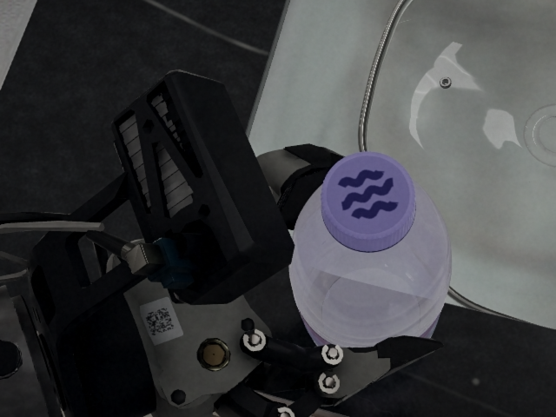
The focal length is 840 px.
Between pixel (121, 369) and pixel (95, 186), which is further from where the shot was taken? pixel (95, 186)
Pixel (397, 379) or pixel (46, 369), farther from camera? pixel (397, 379)
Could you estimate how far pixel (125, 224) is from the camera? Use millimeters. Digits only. 553
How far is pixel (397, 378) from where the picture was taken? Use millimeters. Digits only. 501
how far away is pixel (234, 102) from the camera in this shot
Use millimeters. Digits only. 572
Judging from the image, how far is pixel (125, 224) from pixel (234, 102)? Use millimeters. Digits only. 110
